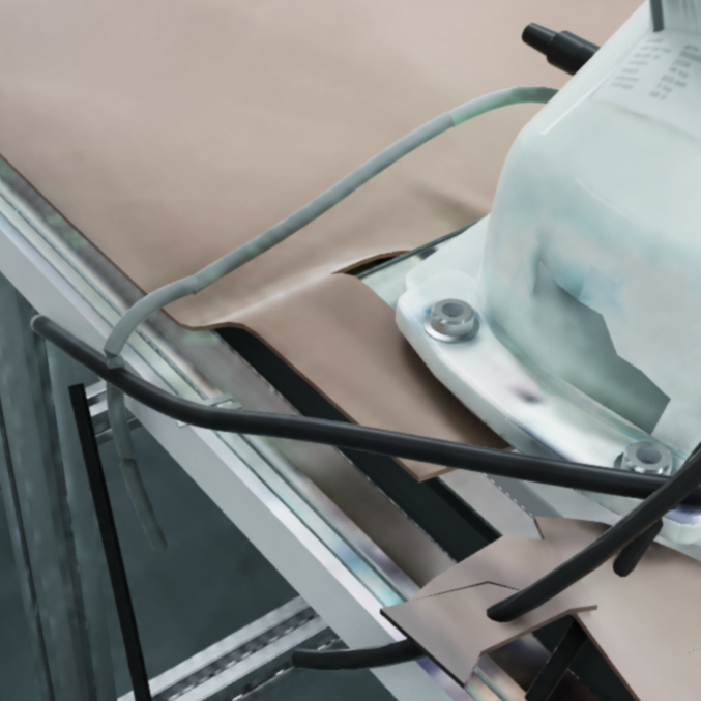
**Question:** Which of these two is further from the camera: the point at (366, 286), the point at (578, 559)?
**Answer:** It's the point at (366, 286).

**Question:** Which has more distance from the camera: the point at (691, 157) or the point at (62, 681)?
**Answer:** The point at (62, 681), by depth.

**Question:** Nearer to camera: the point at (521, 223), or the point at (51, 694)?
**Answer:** The point at (521, 223), it seems.

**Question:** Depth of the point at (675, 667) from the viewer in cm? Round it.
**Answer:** It's about 34 cm away.

